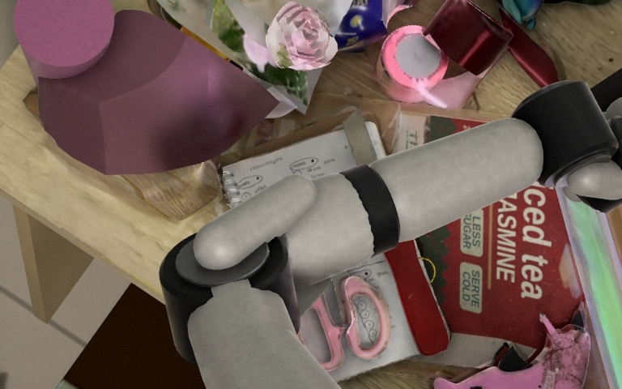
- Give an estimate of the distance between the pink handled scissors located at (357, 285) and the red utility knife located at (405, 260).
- around 0.04 m
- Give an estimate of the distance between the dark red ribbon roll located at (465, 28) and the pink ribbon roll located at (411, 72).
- around 0.06 m
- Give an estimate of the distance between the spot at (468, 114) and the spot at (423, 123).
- around 0.04 m
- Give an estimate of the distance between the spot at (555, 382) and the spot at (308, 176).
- around 0.27 m
